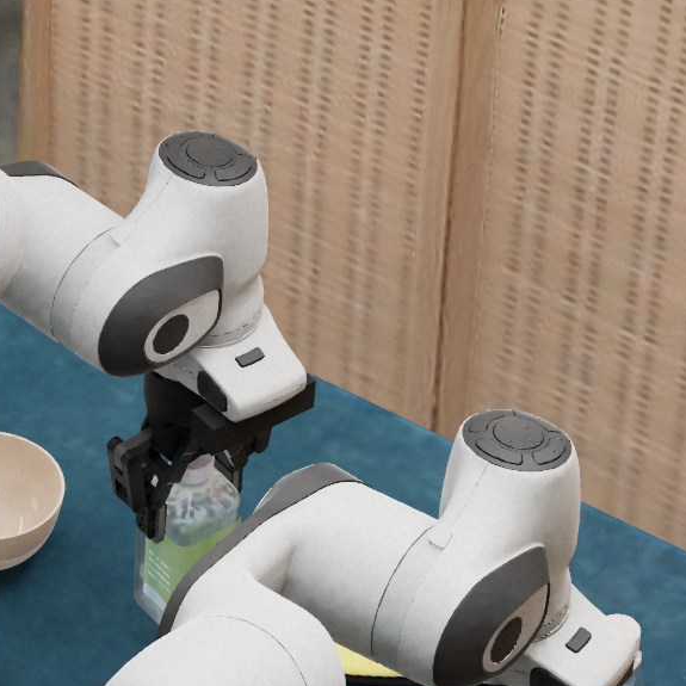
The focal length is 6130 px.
The range from the camera to the spot at (x=116, y=224) is 4.19 m.
Checking the spot at (x=264, y=433) against the spot at (x=375, y=580), the farther from the camera turns out to be the spot at (x=264, y=433).
Between the spot at (x=375, y=580) and the spot at (x=477, y=598), the distance is 0.06 m.
The depth of the spot at (x=477, y=598) is 3.74 m.
The z-distance from the camera to the spot at (x=447, y=476) is 3.81 m.
Going straight from the spot at (x=116, y=224) to the spot at (x=426, y=655) covers 0.56 m.
In the real scene, the spot at (x=447, y=476) and the spot at (x=539, y=656) are separated by 0.14 m, point to point.
From the lens, the spot at (x=426, y=655) is about 3.74 m away.
